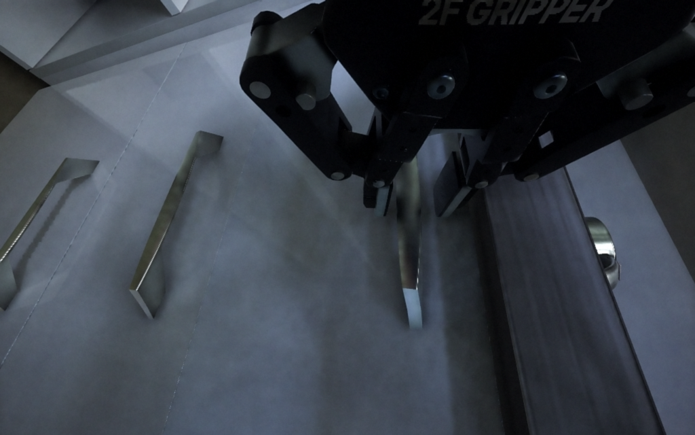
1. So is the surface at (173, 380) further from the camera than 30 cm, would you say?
No.
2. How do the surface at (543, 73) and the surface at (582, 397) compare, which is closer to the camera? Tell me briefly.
the surface at (543, 73)
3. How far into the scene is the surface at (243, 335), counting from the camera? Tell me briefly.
It's 17.8 cm away.
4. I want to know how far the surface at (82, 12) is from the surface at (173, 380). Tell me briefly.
I get 88.8 cm.
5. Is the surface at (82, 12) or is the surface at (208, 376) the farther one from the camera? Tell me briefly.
The surface at (82, 12) is farther.
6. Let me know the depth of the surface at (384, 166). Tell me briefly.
About 10.8 cm from the camera.
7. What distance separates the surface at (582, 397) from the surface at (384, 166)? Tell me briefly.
About 11.1 cm apart.
